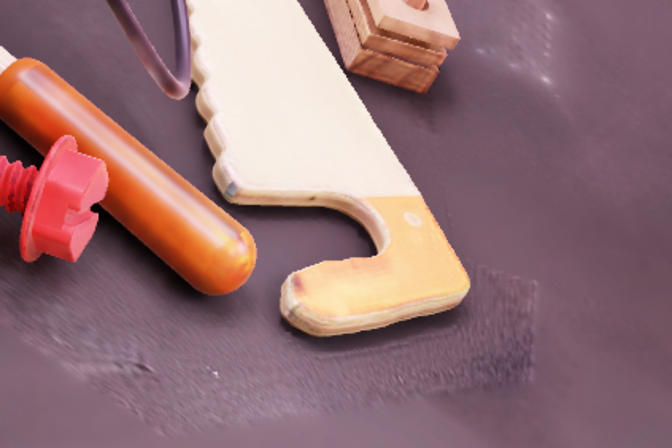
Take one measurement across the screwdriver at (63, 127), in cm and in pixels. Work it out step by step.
Actual size ≈ 1.9 cm
Endpoints: (41, 153), (88, 100)
Size in pixels = sqrt((88 - 41)^2 + (153 - 100)^2) = 71 px
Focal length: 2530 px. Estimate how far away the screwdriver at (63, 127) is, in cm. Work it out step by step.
Distance from the camera = focal length * actual size / size in pixels = 2530 * 1.9 / 71 = 67.7 cm
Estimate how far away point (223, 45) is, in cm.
76.3
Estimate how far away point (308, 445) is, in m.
0.658
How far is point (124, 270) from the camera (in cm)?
67.6
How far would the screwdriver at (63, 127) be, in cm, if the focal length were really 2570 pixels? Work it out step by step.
Distance from the camera = focal length * actual size / size in pixels = 2570 * 1.9 / 71 = 68.8 cm
